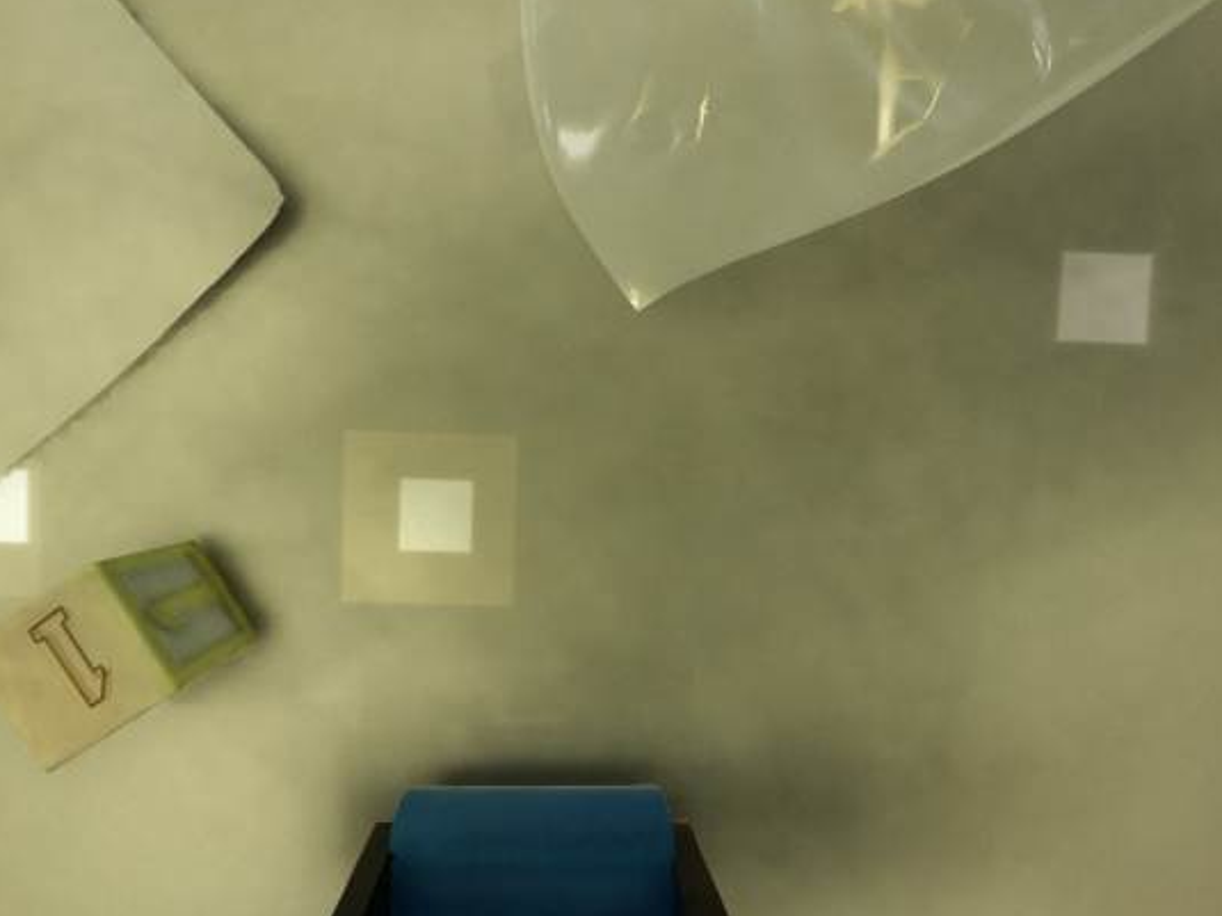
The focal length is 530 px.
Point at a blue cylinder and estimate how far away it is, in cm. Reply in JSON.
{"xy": [526, 837], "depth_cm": 11.0}
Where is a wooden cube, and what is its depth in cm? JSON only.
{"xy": [174, 627], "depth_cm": 10.9}
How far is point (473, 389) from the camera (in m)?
0.130
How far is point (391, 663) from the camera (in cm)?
13.2
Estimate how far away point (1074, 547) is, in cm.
13.4
